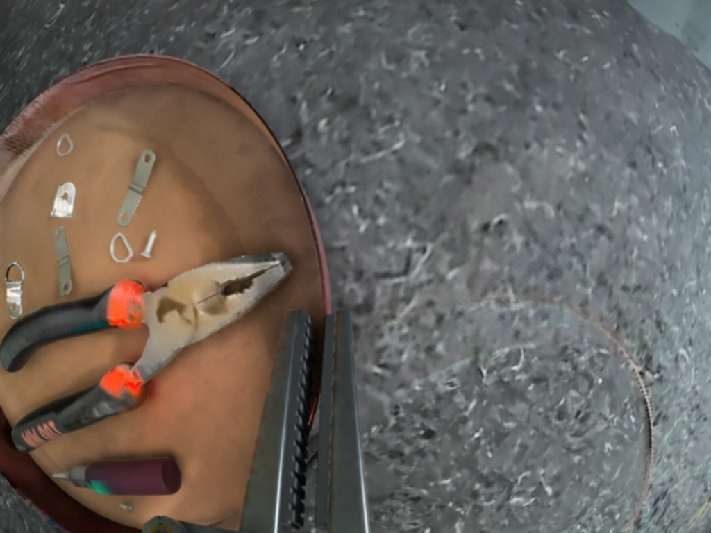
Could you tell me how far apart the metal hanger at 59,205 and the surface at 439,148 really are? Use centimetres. 18.9
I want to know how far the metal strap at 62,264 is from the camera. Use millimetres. 136
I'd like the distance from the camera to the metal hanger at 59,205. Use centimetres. 13.8
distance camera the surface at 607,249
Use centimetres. 15.4
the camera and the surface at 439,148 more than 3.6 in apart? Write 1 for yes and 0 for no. 1
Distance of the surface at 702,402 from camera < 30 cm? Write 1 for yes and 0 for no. 1
